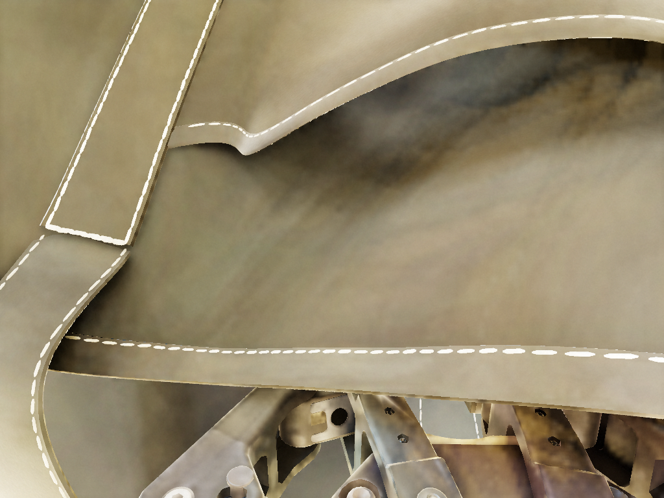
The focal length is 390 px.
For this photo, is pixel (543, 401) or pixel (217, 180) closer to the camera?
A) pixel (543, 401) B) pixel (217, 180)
A
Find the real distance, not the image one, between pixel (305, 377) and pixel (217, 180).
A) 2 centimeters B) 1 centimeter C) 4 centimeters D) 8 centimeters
D
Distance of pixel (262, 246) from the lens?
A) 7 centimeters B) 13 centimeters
B
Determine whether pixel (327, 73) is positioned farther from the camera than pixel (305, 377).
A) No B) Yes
B
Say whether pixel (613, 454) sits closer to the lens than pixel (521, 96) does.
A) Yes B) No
A
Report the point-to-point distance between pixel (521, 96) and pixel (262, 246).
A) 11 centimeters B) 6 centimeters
A
